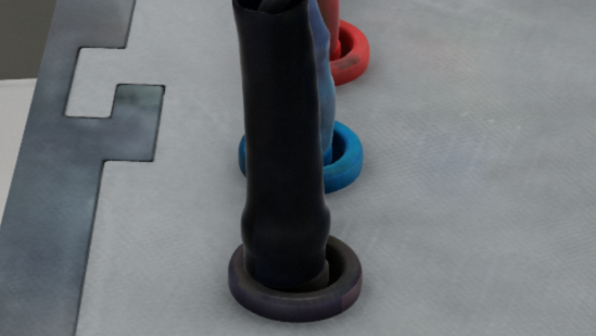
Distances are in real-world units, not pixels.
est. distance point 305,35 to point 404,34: 64 mm
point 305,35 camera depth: 220 mm
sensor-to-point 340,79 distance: 272 mm
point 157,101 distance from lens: 268 mm
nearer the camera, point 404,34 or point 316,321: point 316,321
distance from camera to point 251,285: 234 mm
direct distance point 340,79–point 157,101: 22 mm
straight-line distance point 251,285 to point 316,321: 7 mm
